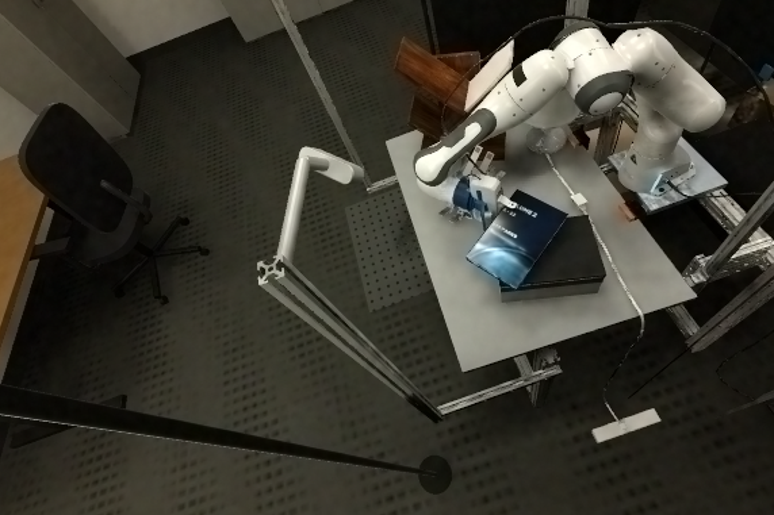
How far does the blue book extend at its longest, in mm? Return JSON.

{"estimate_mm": 239}

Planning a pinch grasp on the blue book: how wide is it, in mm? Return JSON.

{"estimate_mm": 152}

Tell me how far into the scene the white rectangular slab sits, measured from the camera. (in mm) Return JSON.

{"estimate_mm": 1135}

